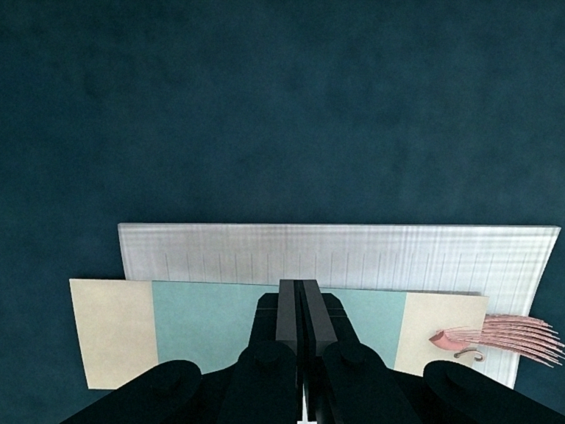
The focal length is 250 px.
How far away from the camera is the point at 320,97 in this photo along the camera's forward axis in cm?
10.7

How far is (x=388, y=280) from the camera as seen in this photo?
0.423 ft

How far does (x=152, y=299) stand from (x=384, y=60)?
0.508ft

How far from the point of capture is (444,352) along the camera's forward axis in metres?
0.134

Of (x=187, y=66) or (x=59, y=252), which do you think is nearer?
(x=187, y=66)

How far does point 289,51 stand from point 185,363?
11.1cm

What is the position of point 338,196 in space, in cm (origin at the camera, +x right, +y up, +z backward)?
(2.7, 0.7, -12.0)

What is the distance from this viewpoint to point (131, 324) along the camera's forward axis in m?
0.132

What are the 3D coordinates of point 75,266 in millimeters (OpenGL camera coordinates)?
(-108, -28, -131)

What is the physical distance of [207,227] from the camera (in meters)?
0.121

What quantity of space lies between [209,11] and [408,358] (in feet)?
0.618

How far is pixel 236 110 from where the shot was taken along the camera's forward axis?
10.9 cm

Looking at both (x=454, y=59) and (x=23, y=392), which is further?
(x=23, y=392)

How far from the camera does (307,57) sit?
0.103 m

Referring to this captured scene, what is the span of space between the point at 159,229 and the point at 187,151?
4.0 centimetres

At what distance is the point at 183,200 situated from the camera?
0.395 feet

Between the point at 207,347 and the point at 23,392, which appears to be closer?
the point at 207,347

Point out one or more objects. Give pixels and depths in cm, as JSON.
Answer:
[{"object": "notebook", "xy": [360, 258], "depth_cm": 12.6}]
